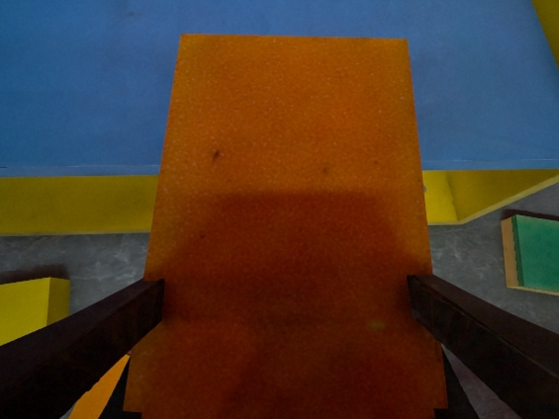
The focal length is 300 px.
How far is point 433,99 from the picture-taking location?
173mm

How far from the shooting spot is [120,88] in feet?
0.571

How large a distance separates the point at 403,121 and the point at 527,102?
154mm

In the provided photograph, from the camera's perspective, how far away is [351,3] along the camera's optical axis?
0.197 metres

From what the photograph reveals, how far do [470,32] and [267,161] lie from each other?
200 millimetres

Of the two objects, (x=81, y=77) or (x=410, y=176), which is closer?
(x=410, y=176)

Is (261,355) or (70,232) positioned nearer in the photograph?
(261,355)

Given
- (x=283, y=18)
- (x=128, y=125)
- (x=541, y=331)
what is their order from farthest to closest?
(x=283, y=18) > (x=128, y=125) > (x=541, y=331)

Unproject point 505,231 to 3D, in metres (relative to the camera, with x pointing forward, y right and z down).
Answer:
(0.293, 0.229, 0.022)

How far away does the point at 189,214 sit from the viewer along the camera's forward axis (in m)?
0.074

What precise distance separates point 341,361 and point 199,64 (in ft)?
0.286

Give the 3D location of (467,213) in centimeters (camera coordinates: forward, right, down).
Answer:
(27.2, 17.7, 0.4)

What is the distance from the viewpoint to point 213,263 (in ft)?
0.233

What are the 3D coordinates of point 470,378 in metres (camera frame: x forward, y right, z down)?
(0.255, 0.168, 0.149)

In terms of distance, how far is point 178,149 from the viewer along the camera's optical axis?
0.260 feet

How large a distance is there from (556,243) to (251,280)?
33.7cm

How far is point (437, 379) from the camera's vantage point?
0.062 meters

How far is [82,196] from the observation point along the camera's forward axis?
0.293 meters

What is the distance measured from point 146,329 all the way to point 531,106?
8.93 inches

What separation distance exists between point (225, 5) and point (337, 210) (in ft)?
0.617

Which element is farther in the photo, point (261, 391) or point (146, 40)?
point (146, 40)

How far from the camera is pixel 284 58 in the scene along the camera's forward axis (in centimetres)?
8.7

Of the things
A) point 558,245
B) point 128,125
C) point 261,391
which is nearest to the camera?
point 261,391
